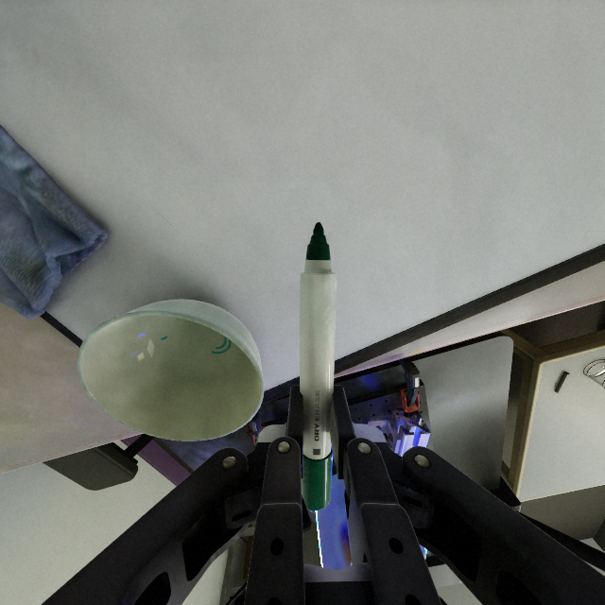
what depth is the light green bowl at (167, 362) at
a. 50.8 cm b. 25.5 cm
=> b. 25.5 cm
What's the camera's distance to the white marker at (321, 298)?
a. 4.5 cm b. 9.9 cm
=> b. 9.9 cm
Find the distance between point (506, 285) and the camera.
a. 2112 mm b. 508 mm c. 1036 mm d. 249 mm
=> d. 249 mm
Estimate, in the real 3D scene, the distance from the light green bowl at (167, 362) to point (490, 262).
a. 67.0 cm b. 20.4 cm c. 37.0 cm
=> c. 37.0 cm
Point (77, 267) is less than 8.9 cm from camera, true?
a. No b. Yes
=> a. No
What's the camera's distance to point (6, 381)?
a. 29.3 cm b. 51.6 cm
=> a. 29.3 cm
